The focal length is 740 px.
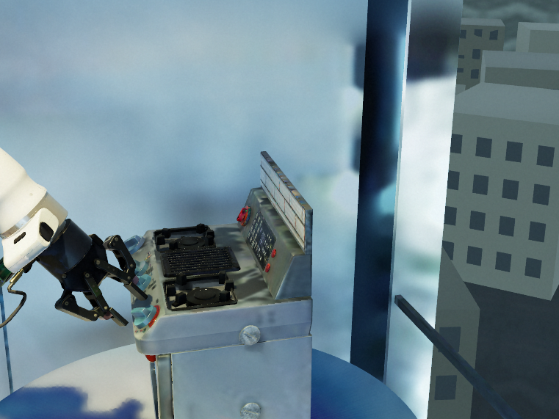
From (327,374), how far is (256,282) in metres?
0.498

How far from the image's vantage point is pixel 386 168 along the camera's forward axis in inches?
86.95

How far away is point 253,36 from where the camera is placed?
6.346 feet

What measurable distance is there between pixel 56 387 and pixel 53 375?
49 mm

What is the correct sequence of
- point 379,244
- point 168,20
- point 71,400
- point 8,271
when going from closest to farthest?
point 8,271
point 71,400
point 168,20
point 379,244

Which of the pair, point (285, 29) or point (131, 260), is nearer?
point (131, 260)

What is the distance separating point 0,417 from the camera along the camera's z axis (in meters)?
1.528

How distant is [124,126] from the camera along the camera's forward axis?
6.303ft

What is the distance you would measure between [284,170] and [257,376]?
953mm

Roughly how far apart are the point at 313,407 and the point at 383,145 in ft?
2.971

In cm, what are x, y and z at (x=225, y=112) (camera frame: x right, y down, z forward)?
(-14.5, -26.1, 198.4)

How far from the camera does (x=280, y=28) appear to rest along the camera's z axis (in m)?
1.948

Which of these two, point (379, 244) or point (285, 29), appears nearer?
point (285, 29)

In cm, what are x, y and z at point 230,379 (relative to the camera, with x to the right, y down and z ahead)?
(-7.8, 27.1, 120.9)

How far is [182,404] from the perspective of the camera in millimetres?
1205

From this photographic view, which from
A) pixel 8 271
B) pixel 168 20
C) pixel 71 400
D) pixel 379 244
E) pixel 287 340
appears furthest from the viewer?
pixel 379 244

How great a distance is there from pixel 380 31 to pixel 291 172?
47.5 centimetres

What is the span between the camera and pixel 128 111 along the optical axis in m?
1.911

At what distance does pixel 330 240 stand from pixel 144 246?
0.886 meters

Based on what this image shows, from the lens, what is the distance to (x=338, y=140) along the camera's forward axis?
6.914ft

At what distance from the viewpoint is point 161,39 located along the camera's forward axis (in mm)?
1872

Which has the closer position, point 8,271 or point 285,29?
point 8,271

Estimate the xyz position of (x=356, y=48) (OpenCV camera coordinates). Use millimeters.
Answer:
(215, -449, 2028)
